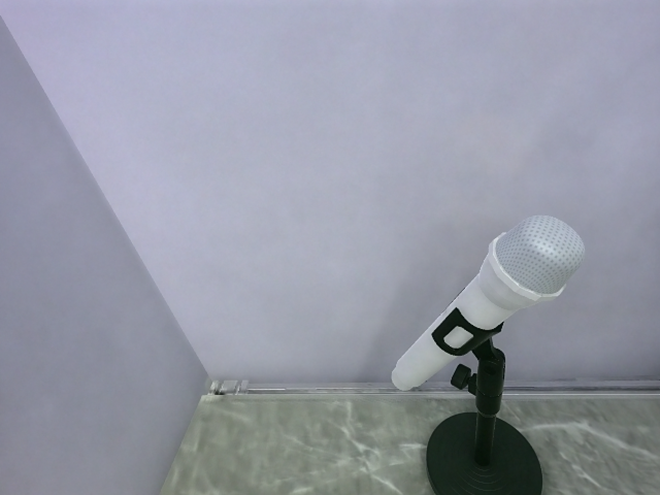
Q: What's the depth of the white microphone at pixel (543, 257) in this frame in inches? Roughly is fine.
A: 8
Q: Depth estimate for the black round stand at pixel (464, 450), please. Report lengths in inches. Roughly is fine.
A: 16
Q: Tell me if the spot at (144, 374) is farther away than the spot at (38, 166).
A: yes
Q: Tell me how far it is between the spot at (38, 166) and the white microphone at pixel (543, 257). Report lengths in inches. Roughly is fine.
A: 16
Q: Does the spot at (375, 418) or the spot at (259, 359) sit farther from the camera?
A: spot at (259, 359)
